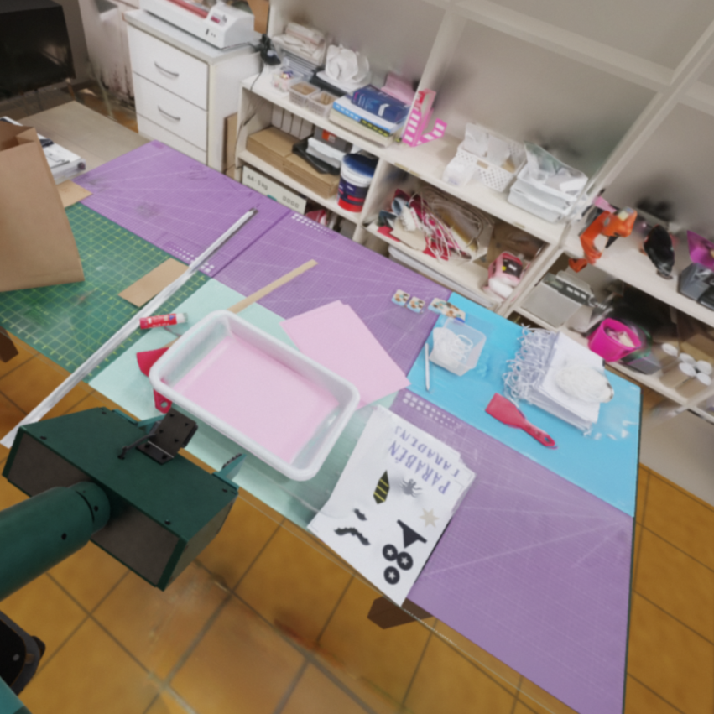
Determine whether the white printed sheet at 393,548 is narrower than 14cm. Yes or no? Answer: No.
